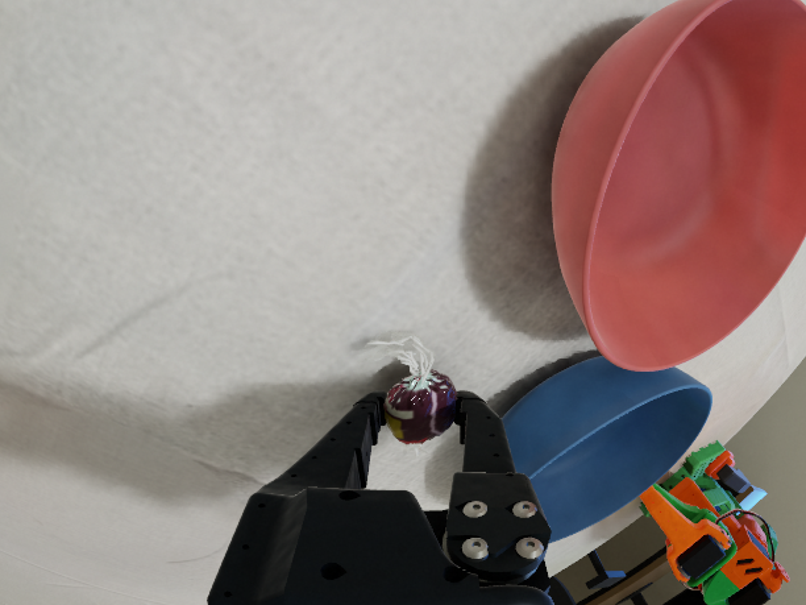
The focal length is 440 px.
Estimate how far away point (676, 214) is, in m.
0.161
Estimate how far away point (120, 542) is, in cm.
17.5
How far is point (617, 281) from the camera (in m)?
0.154
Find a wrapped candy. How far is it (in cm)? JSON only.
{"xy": [432, 397], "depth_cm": 14.0}
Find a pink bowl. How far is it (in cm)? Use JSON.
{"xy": [726, 183], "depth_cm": 15.5}
